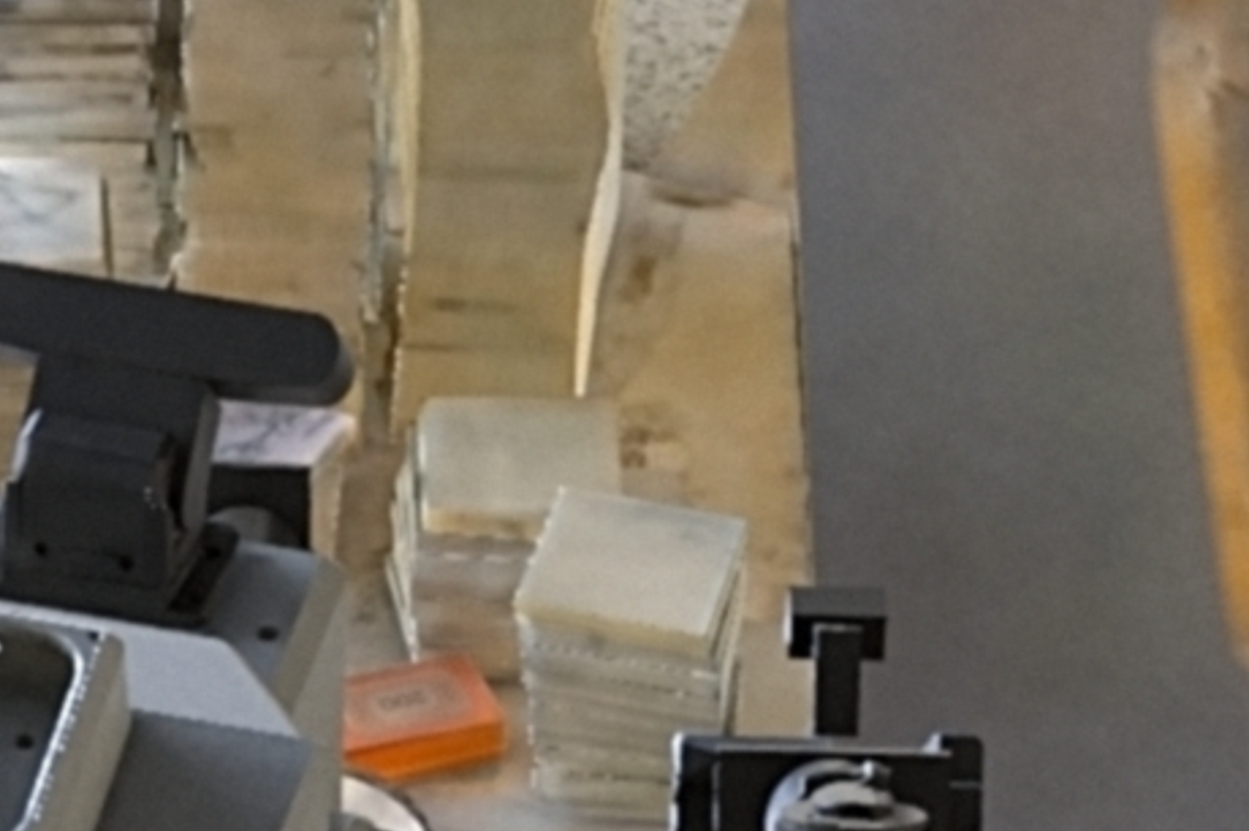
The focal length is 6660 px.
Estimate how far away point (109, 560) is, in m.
2.633
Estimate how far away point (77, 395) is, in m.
2.640
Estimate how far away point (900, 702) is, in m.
4.884
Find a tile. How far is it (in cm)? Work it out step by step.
Pixel: (492, 468)
Edge pixels: (421, 469), (621, 466)
Apparent size = sqrt((621 - 421)**2 + (469 - 466)**2) = 200 px
True size ~ 10.8 cm
Depth = focal length * true size / apparent size = 6660 * 10.8 / 200 = 359.6 cm
